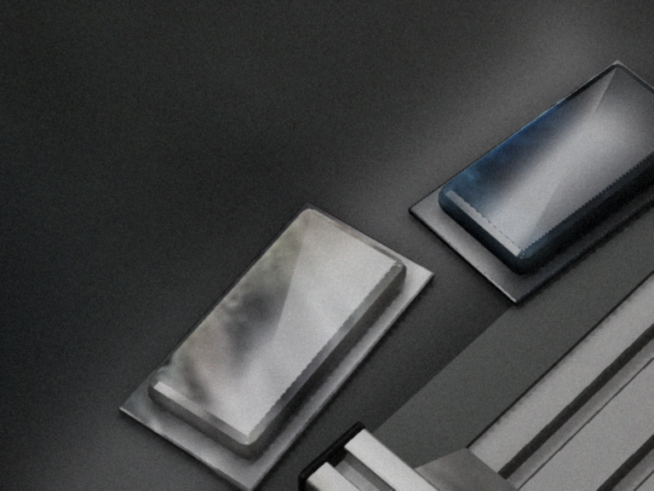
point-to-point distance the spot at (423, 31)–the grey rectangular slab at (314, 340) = 16.9 cm
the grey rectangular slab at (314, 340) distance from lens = 75.7 cm
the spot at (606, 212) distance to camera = 80.2 cm
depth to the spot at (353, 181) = 82.0 cm
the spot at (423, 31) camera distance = 86.6 cm
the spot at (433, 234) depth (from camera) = 80.5 cm
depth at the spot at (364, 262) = 77.8 cm
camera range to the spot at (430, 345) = 77.5 cm
